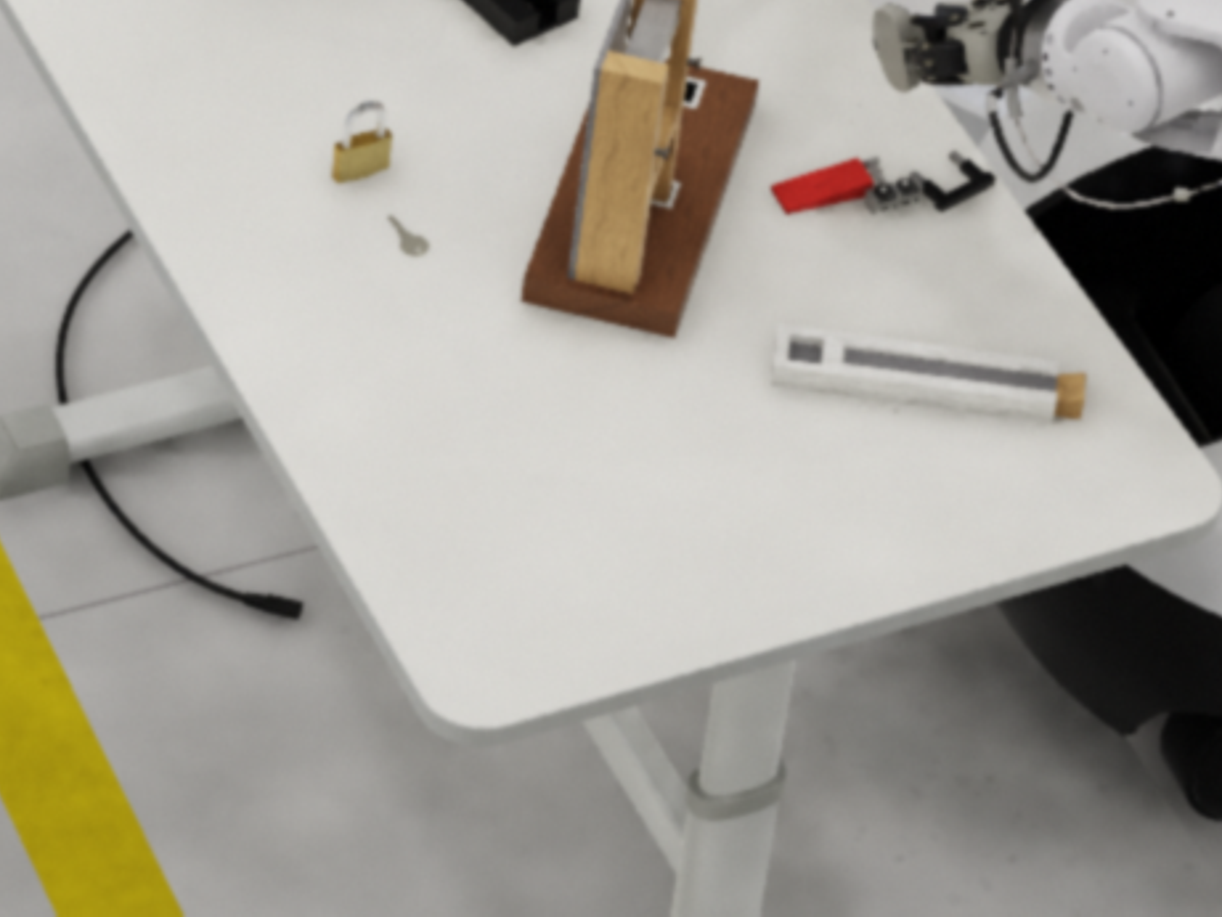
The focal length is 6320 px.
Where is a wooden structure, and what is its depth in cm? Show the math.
Pixel: (616, 215)
Opposite edges: (575, 141), (726, 191)
Apparent size = √((726 − 575)² + (191 − 141)²) = 159 px
Actual size ≈ 11.2 cm
Distance = focal length × actual size / apparent size = 6320 × 11.2 / 159 = 445.2 cm
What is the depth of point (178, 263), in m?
4.355
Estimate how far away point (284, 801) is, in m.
4.815
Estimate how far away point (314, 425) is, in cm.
425.0
